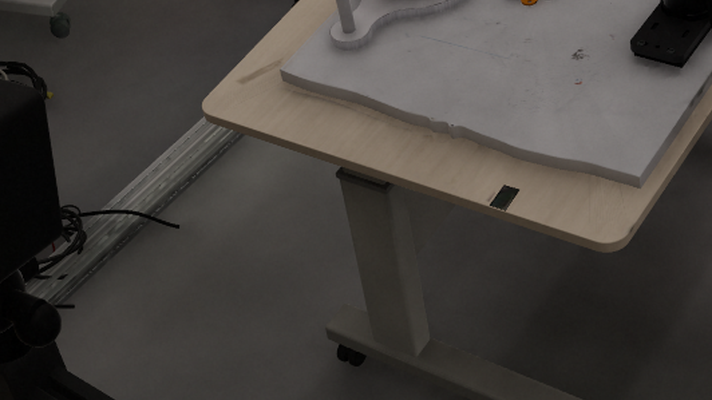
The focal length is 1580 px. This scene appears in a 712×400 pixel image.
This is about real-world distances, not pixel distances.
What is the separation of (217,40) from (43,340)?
6.829ft

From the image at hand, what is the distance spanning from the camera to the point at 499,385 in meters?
2.341

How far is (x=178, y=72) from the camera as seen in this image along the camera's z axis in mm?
3128

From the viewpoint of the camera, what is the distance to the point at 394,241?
7.301ft

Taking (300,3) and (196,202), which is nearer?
(300,3)

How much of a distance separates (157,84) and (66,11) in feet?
1.212

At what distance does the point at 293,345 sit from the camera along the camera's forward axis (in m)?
2.562

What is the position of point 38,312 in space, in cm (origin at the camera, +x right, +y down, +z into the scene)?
(-23.3, 8.3, 114.5)

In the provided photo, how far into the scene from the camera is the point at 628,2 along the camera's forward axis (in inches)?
80.85

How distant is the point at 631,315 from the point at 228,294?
2.174ft

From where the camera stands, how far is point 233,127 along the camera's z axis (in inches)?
80.07

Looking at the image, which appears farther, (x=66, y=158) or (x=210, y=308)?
(x=66, y=158)

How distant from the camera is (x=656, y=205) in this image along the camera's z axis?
2674 millimetres

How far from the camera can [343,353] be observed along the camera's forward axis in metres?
2.497

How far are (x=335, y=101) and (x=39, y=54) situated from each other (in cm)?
138.2

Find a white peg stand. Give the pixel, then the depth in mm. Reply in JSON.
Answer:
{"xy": [372, 11], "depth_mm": 2094}

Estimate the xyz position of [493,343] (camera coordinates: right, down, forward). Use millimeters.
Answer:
(214, 224, 2508)

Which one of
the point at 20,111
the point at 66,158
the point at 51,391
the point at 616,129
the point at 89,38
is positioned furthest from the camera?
the point at 89,38
